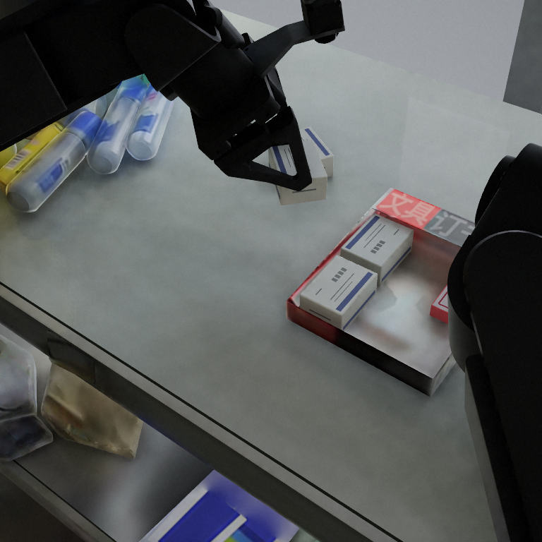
> How far apart are the blue capped glue bottle at (33, 186) and the surface at (303, 37) in real space, point to point?
11.6 inches.
> Of the two, the white pack at (292, 197) and the dark packet at (15, 444), which one is farther back?
The dark packet.
> Give me the range from the camera to the blue capped glue bottle at (33, 186).
26.8 inches.
> Give the range difference of the surface at (202, 44) relative to the surface at (502, 536).
7.7 inches.
> Say the depth of the surface at (154, 93).
30.6 inches.
> please estimate depth for the surface at (179, 414)
21.1 inches.
> How far from the camera would you say the surface at (199, 541) is?
37.4 inches.
> Less than 40 inches from the camera: is that where the surface at (303, 37) is?
Yes.
